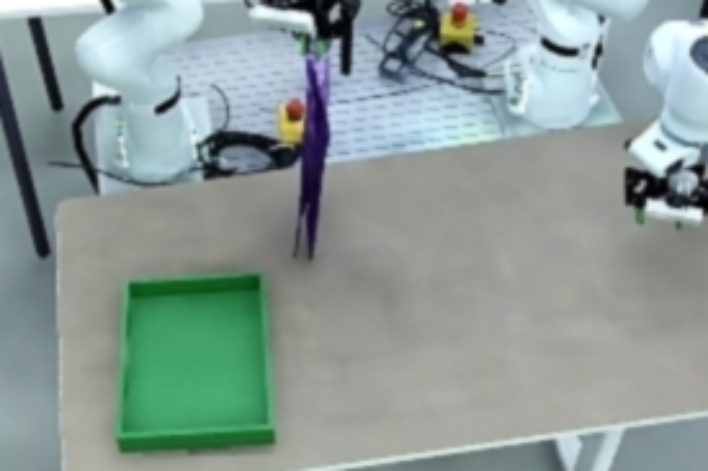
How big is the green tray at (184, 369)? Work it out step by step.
True span ≈ 23.8 cm
Edge pixels: (118, 366), (270, 357)
Span in the image = √((270 − 118)² + (366 − 357)²) = 152 px
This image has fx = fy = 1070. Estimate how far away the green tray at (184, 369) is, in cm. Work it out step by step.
Depth = focal length × true span / span in the image = 1070 × 23.8 / 152 = 167.5 cm
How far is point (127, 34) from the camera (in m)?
1.871
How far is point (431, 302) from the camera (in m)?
1.750
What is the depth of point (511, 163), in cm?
195.4
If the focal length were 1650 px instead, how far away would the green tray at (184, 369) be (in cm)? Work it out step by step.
Depth = focal length × true span / span in the image = 1650 × 23.8 / 152 = 258.4 cm
